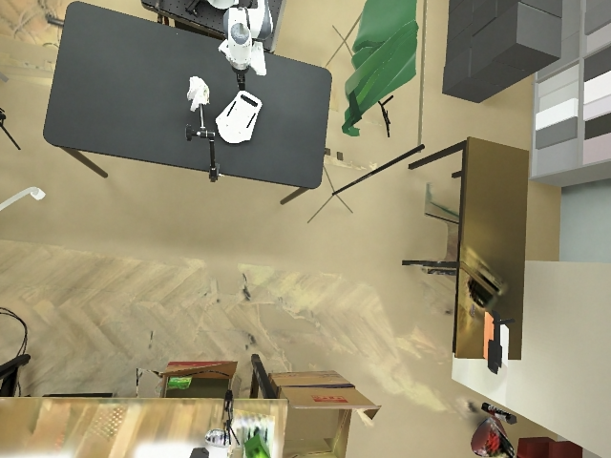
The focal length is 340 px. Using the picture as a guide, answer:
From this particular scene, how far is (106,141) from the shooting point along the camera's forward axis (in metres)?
1.557

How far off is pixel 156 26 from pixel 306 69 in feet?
2.545

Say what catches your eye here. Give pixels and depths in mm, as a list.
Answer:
- black clamp (214, 174): 1604 mm
- white cloth (202, 94): 1475 mm

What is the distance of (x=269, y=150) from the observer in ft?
5.804

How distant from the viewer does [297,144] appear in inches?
71.41

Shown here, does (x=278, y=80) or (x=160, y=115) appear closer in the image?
(x=160, y=115)

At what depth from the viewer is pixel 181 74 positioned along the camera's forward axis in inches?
65.77

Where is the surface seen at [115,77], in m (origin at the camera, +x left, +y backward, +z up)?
(0.895, -1.585, 0.711)

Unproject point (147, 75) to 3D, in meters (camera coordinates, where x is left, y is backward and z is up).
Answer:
(0.761, -1.626, 0.738)

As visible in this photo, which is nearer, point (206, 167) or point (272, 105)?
point (206, 167)

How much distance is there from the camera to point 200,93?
4.780 feet

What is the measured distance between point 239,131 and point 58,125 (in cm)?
79.3

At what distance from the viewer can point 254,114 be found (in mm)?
1759

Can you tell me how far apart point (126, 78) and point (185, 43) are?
0.341m

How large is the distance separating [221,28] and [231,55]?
0.575 metres

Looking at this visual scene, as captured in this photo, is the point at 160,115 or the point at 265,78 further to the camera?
the point at 265,78

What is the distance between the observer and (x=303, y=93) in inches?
72.53

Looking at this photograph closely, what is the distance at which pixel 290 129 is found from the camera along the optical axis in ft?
5.935
